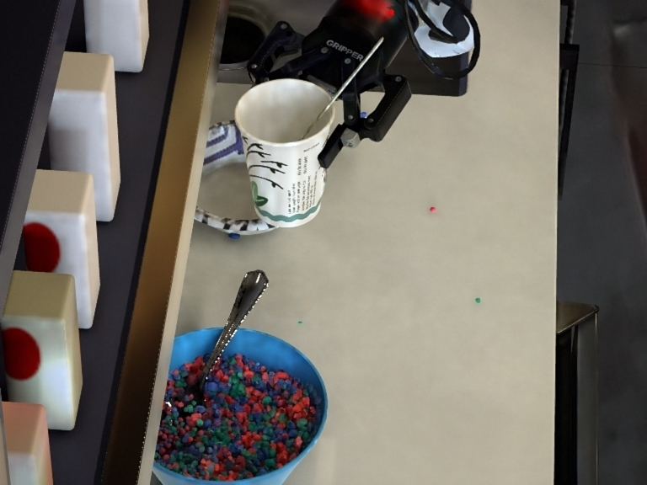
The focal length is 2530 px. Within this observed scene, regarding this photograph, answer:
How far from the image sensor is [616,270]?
3.56 metres

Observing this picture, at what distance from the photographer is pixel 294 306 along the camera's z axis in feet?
7.51

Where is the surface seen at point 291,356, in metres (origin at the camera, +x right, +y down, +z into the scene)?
(-0.028, 0.098, 2.164)

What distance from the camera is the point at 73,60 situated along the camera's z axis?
4.599ft

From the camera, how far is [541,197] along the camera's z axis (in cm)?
239.8

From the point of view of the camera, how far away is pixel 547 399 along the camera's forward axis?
221.3 cm

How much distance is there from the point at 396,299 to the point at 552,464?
9.19 inches

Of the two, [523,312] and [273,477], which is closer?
[273,477]

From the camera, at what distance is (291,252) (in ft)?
7.67

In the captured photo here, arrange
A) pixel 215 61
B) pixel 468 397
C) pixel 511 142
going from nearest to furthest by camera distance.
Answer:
pixel 215 61
pixel 468 397
pixel 511 142

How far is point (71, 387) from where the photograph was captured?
1.31 metres

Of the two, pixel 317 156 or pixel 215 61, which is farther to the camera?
pixel 317 156

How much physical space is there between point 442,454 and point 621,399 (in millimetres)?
1253

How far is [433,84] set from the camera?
2.75m

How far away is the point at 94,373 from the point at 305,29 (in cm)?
150.0

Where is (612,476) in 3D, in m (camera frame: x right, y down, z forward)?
(0.375, 0.304, 3.286)

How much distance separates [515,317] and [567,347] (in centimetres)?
7.9
